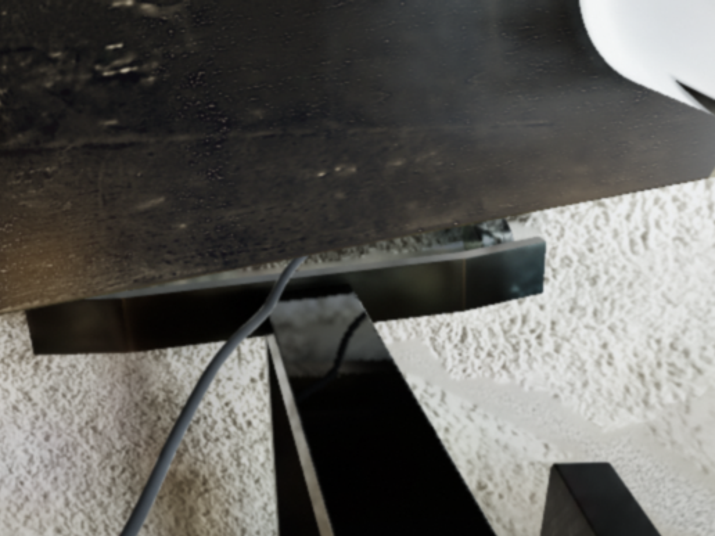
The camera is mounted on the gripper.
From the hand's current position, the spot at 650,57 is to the right.
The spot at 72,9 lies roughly 42.5 centimetres from the fingertips.
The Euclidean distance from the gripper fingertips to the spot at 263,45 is 42.4 centimetres.
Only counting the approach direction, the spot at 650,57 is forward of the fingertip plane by 36.8 centimetres.
